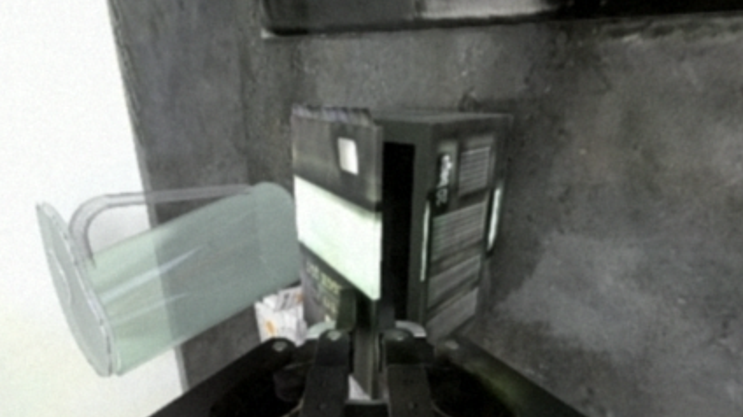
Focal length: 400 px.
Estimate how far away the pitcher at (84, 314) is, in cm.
27.2
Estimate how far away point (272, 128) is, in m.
0.370
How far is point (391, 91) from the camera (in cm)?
27.2
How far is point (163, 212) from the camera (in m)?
0.365
